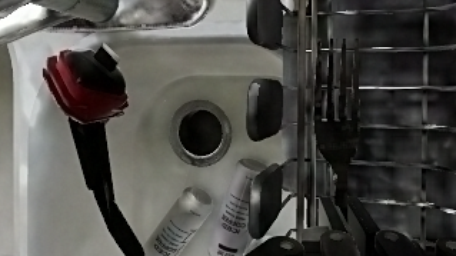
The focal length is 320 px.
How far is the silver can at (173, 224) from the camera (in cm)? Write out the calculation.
Real size ≈ 5.5 cm
Edges: (164, 217), (191, 238)
Size in the image = √((191 - 164)² + (238 - 217)²) = 34 px
Depth = focal length × real size / size in the image = 320 × 5.5 / 34 = 51.8 cm
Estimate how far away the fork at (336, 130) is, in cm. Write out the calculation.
Real size ≈ 2.2 cm
Edges: (314, 130), (360, 130)
Size in the image = 360 - 314 = 46 px
Depth = focal length × real size / size in the image = 320 × 2.2 / 46 = 15.3 cm
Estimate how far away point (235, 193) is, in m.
0.483
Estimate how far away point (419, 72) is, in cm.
28.1
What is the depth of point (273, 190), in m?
0.214
